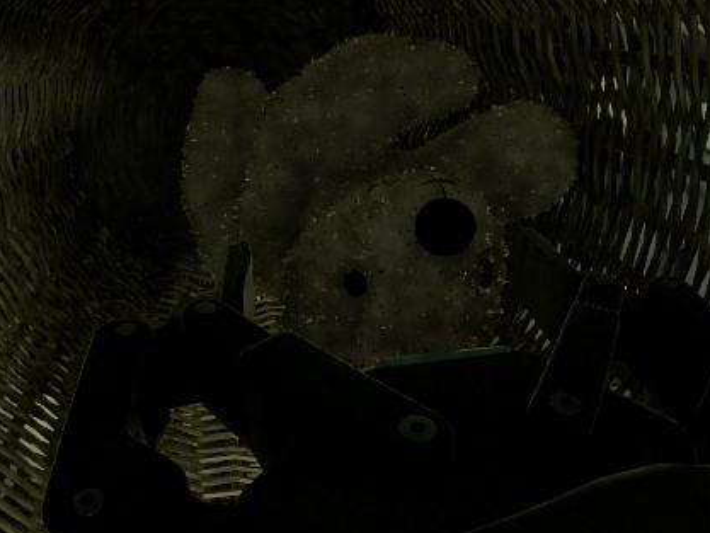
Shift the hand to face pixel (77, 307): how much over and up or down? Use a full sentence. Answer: Before approaching pixel (77, 307), the arm must first move 12.5 centimetres left and 4.1 centimetres down.
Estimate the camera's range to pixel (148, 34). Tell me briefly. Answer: In camera coordinates, pixel (148, 34) has a depth of 22.7 centimetres.
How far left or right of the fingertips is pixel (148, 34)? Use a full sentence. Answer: To line the gripper up with pixel (148, 34), it needs to move 9.7 centimetres left.
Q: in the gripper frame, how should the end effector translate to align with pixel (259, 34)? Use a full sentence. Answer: The lateral and vertical move bringing the gripper in line with pixel (259, 34) is 4.4 centimetres left and 6.9 centimetres up.
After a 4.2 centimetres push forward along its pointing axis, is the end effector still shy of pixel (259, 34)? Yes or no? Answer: yes
